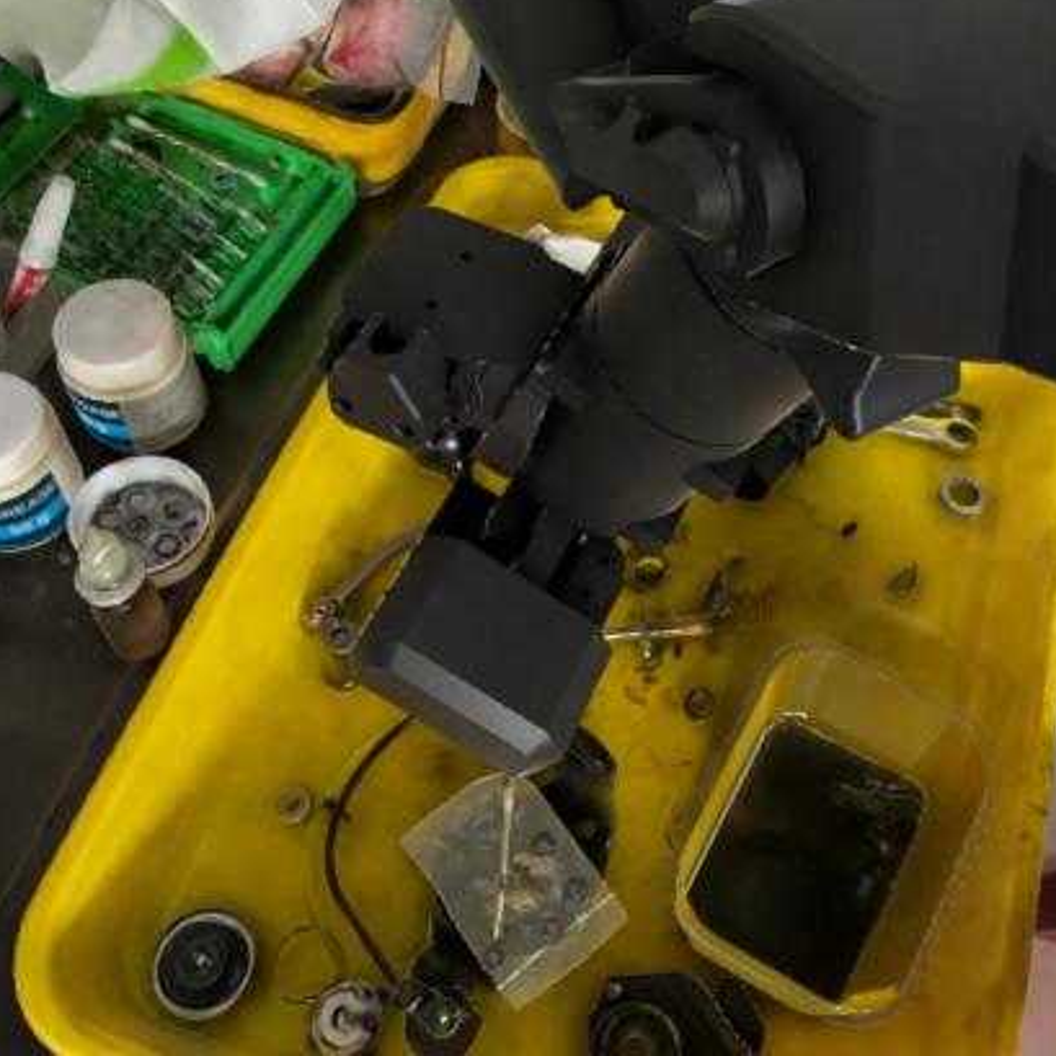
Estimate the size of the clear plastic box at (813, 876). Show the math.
True size ≈ 10.9 cm
Endpoints: (758, 988), (911, 683)
Size in pixels = √((911 − 758)² + (988 − 683)²) = 341 px
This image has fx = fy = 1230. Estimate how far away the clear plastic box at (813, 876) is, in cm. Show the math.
Distance = focal length × true size ÷ size in pixels = 1230 × 10.9 ÷ 341 = 39.3 cm
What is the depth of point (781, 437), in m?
0.473
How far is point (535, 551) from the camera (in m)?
0.339
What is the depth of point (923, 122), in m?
0.178
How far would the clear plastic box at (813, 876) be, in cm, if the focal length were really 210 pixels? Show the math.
Distance = focal length × true size ÷ size in pixels = 210 × 10.9 ÷ 341 = 6.7 cm
